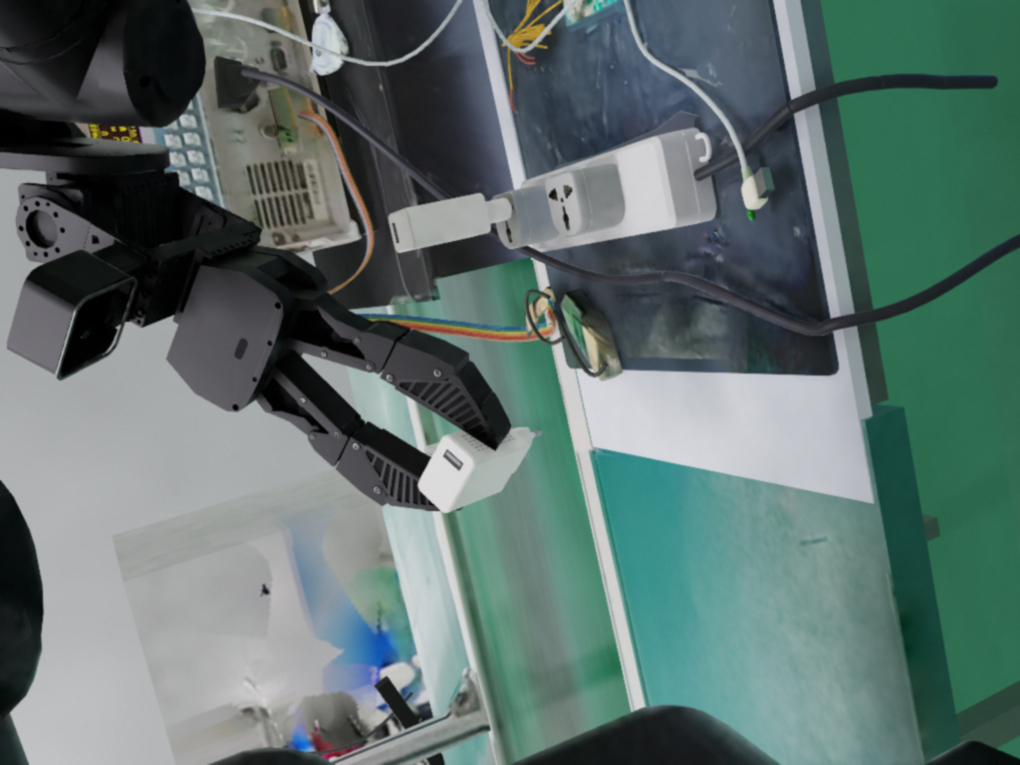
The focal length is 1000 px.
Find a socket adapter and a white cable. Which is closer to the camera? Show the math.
Socket adapter: at (578, 214), depth ≈ 56.1 cm
White cable: at (455, 6), depth ≈ 69.5 cm
Comparison: 56.1 < 69.5
Answer: socket adapter
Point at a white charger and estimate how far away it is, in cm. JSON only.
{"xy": [462, 482], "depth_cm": 52.7}
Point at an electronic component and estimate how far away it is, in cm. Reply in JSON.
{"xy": [595, 330], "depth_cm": 68.2}
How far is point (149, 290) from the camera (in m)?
0.520
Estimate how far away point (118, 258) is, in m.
0.503
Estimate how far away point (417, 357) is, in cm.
53.2
